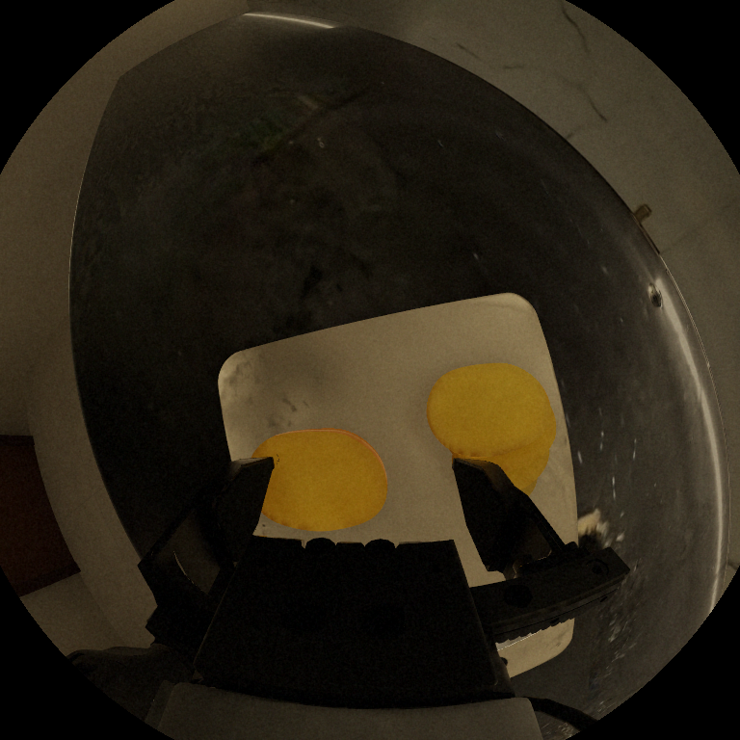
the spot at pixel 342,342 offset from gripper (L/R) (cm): left 1.2
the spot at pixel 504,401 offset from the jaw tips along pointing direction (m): 0.024
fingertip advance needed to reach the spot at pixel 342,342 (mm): 52
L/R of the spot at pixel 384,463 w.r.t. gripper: right
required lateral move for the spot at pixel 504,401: right
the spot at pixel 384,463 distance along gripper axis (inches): 1.1
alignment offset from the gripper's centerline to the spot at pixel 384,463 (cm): right 1.1, down 1.6
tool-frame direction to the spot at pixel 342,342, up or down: up
